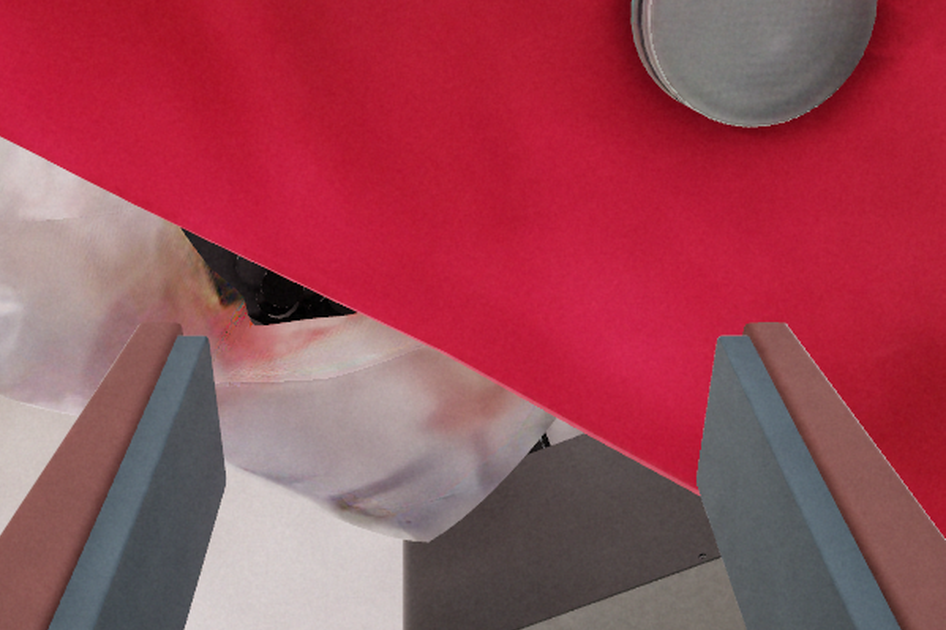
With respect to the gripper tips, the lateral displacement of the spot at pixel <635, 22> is 3 centimeters to the right.
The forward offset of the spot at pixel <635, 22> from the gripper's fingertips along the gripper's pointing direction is 6 centimeters.
